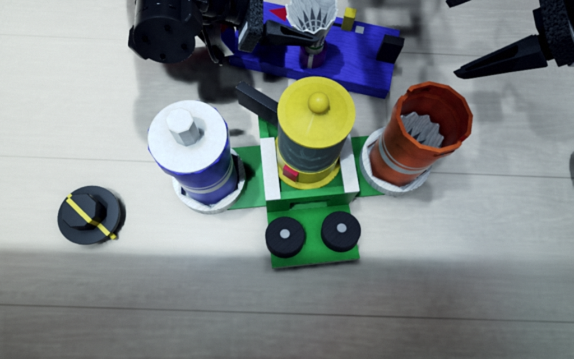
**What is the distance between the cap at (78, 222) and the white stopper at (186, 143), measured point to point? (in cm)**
~20.3 cm.

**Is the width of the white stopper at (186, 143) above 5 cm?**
Yes.

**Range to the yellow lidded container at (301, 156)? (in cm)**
~39.5 cm.

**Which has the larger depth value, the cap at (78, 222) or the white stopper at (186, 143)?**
The cap.

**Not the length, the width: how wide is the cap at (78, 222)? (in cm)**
~7.9 cm.

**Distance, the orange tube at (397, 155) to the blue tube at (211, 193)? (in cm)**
~22.4 cm.

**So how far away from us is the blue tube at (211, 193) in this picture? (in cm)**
~48.0 cm.

